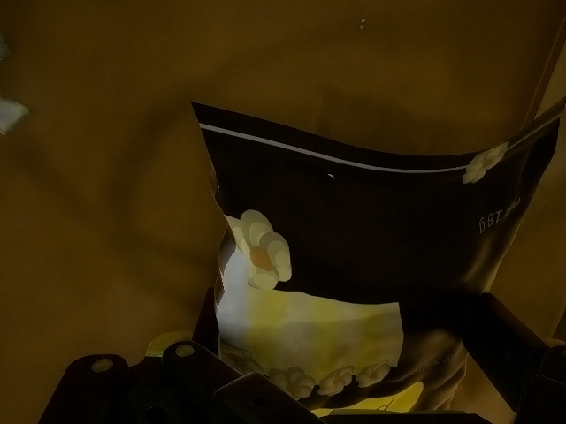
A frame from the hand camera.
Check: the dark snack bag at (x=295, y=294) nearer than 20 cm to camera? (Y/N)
Y
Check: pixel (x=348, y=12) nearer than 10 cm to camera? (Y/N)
N
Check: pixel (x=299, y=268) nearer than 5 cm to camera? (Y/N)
N
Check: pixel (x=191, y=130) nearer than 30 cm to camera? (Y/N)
Y
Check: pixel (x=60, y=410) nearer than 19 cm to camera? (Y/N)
Y
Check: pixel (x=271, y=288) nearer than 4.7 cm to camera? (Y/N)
N
